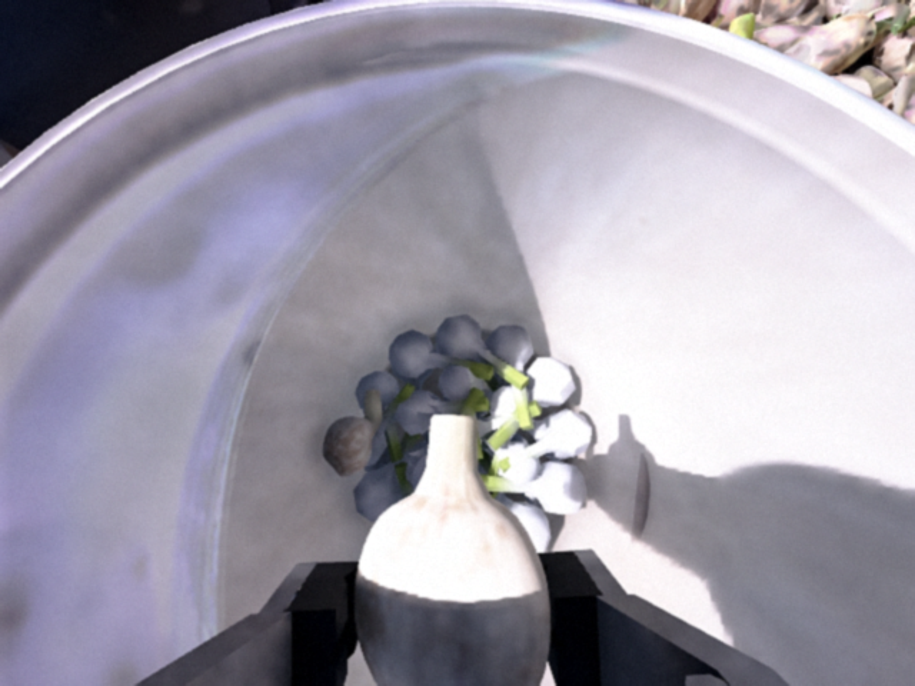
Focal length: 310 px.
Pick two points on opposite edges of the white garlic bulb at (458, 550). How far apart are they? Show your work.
True size ≈ 3.7 cm
Endpoints: (363, 550), (536, 550)
Apparent size = 536 − 363 = 173 px
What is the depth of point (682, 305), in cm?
13.9
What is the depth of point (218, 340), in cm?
14.8
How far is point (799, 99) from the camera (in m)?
0.069
